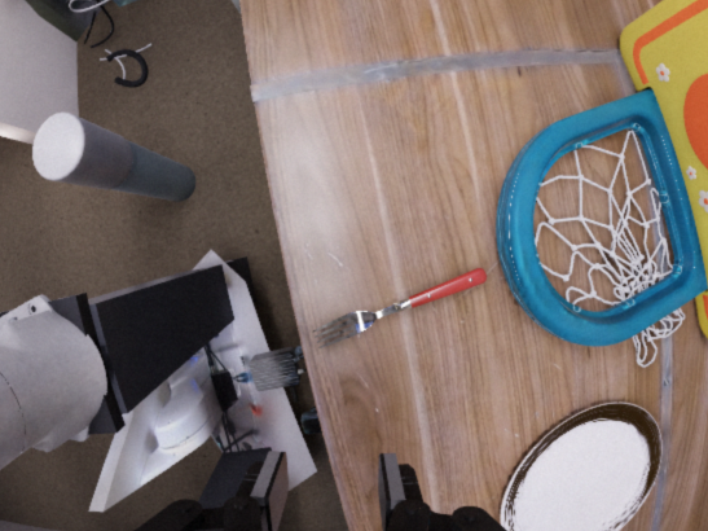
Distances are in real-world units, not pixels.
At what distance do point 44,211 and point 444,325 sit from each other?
1491 mm

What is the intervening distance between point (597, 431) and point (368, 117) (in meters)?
0.49

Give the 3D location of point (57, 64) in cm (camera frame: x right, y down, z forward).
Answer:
(-101.1, -67.2, 110.0)

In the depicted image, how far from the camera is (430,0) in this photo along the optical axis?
1.392ft

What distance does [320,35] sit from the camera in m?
0.42

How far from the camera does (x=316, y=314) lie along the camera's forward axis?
1.479 ft

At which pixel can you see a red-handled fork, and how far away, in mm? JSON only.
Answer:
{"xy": [359, 319], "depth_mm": 451}

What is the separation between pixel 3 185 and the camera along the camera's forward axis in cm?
125.4

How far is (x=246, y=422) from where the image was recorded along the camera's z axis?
105.7 cm

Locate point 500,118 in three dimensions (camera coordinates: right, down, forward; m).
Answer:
(0.163, -0.162, 0.439)

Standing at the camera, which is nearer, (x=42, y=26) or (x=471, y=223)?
(x=471, y=223)

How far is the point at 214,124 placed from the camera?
50.01 inches

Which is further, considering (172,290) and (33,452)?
(33,452)

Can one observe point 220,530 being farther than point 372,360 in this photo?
No

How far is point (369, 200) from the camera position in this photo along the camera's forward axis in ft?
1.45

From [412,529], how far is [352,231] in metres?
0.35

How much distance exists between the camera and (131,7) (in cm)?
121.7

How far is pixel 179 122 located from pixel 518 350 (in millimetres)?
1239
